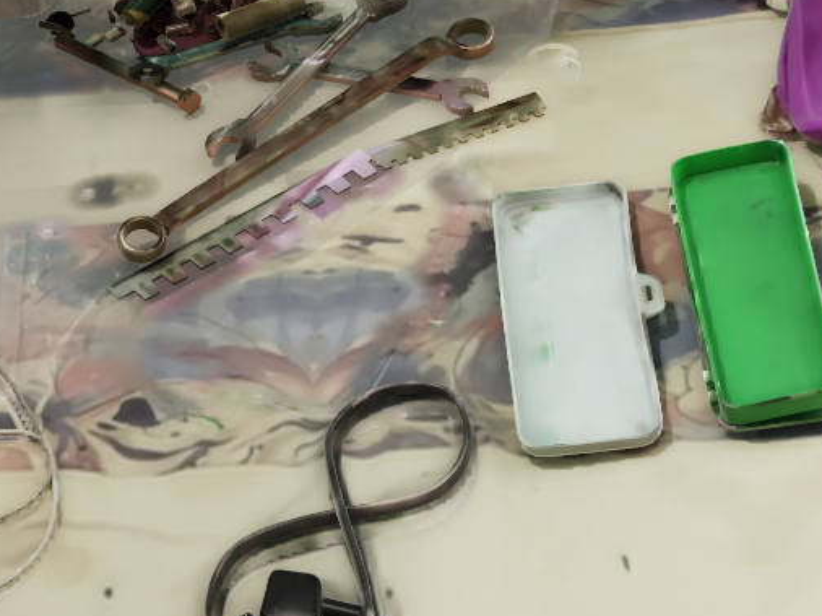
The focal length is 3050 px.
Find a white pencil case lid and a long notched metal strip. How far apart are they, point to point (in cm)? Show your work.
White pencil case lid: pixel (561, 337), depth ≈ 171.2 cm
Long notched metal strip: pixel (280, 208), depth ≈ 179.3 cm
Offset across the image ≈ 18.8 cm
Depth offset = 179.3 - 171.2 = 8.1 cm
Total distance = √(offset across the image² + depth offset²) = √(18.8² + 8.1²) = 20.5 cm
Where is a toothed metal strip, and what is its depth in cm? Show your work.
Location: (506, 117)
Opposite edges: (374, 160), (542, 102)
Apparent span = √((542 - 374)² + (160 - 102)²) = 178 px
True span ≈ 10.9 cm
Distance from the camera = focal length · true span / apparent span = 3050 · 10.9 / 178 = 186.8 cm
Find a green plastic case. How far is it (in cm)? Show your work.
Location: (769, 262)
Opposite edges: (690, 302), (816, 274)
Apparent span = √((816 - 690)² + (302 - 274)²) = 129 px
True span ≈ 7.4 cm
Distance from the camera = focal length · true span / apparent span = 3050 · 7.4 / 129 = 175.0 cm
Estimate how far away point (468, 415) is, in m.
1.68
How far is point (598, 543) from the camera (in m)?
1.62
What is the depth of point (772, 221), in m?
1.75
